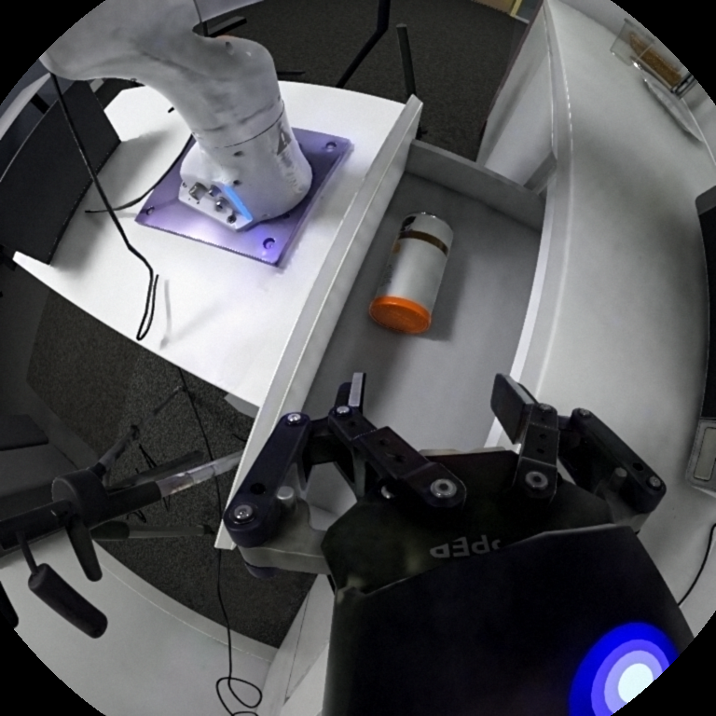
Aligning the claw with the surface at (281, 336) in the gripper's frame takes 15.5 centimeters left and 3.7 centimeters down.
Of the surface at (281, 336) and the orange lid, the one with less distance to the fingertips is the orange lid.
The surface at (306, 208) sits 33.6 centimeters from the gripper's fingertips.
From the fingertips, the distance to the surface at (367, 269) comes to 27.7 centimeters.
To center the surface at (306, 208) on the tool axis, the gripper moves 13.2 centimeters left and 13.4 centimeters up.
